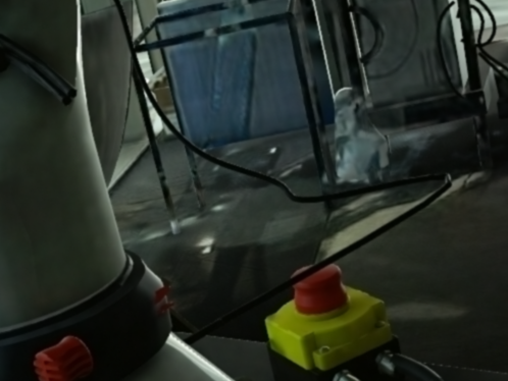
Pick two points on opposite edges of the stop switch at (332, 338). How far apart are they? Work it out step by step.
Real span ≈ 9.8 cm
Edge pixels: (271, 368), (385, 313)
Span in pixels = √((385 − 271)² + (368 − 313)²) = 127 px
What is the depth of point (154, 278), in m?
0.48
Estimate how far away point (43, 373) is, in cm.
42.3
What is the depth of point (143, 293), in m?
0.46
